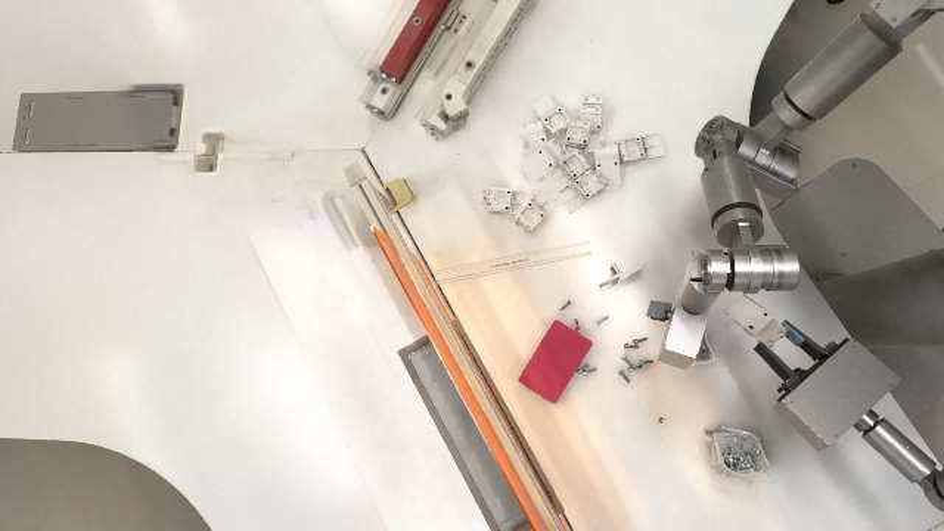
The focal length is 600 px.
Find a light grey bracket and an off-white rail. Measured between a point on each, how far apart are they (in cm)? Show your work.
Light grey bracket: pixel (534, 214), depth ~ 116.9 cm
Off-white rail: pixel (455, 106), depth ~ 115.7 cm
Gap across the image ~ 25.7 cm
Depth gap = 116.9 - 115.7 = 1.2 cm
Straight-line distance = sqrt(gap across the image**2 + depth gap**2) = sqrt(25.7**2 + 1.2**2) = 25.7 cm
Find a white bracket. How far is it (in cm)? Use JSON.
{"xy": [587, 115], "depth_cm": 118.1}
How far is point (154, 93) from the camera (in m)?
1.33
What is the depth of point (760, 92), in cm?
189.8
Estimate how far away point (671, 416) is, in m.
1.09
